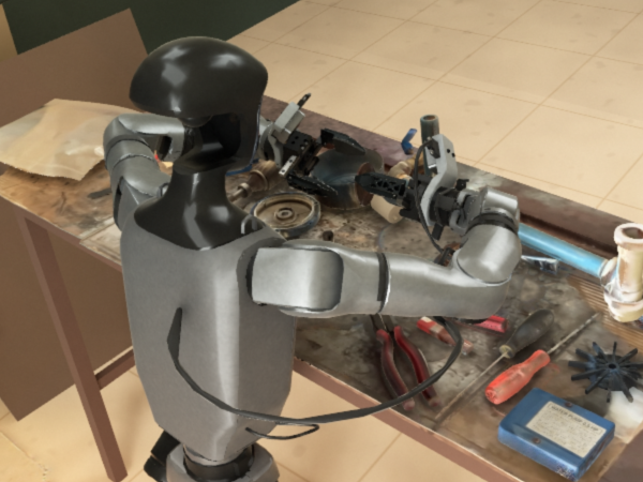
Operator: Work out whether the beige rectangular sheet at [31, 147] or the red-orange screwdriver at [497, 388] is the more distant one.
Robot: the beige rectangular sheet
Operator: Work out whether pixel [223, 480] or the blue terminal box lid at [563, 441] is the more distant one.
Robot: pixel [223, 480]
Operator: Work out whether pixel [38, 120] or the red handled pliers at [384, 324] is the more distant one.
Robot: pixel [38, 120]
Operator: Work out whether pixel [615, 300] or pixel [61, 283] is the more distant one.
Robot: pixel [61, 283]
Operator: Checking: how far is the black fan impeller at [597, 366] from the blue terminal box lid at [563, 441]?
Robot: approx 147mm
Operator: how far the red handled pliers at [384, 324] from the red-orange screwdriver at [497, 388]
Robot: 190mm or so.
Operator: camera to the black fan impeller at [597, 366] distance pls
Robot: Looks like 1014mm.
